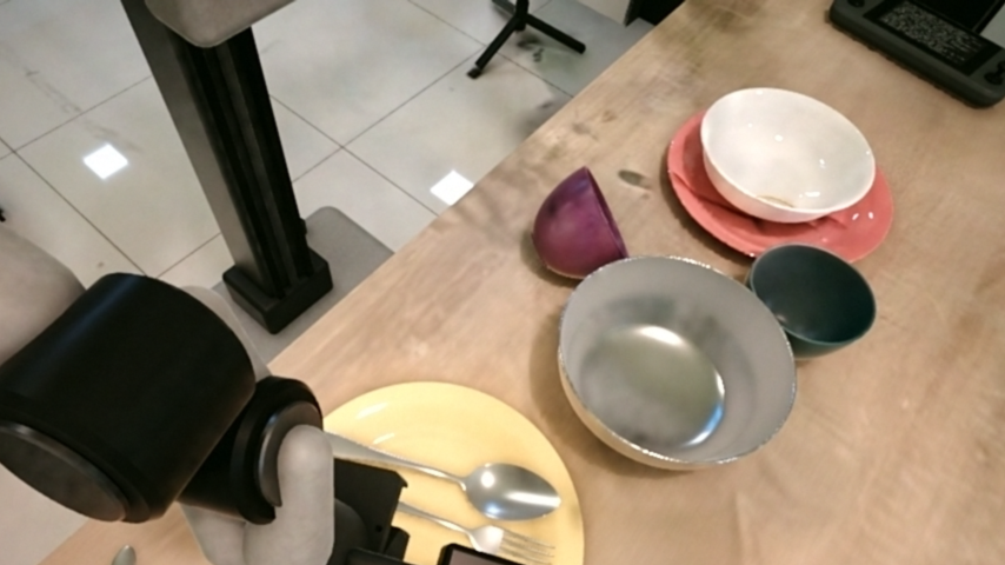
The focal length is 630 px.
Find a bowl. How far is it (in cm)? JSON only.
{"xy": [650, 344], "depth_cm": 54.4}
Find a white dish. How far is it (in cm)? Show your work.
Pixel: (785, 133)
Edges: (704, 155), (873, 155)
Span in pixels = 873 - 704 = 169 px
Actual span ≈ 16.7 cm
Depth = focal length × actual span / span in pixels = 630 × 16.7 / 169 = 62.3 cm
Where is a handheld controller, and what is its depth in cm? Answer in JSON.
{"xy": [986, 86], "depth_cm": 71.3}
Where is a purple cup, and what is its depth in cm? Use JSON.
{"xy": [583, 240], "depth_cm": 52.0}
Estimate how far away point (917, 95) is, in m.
0.740
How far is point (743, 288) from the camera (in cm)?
49.7
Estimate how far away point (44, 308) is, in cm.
18.8
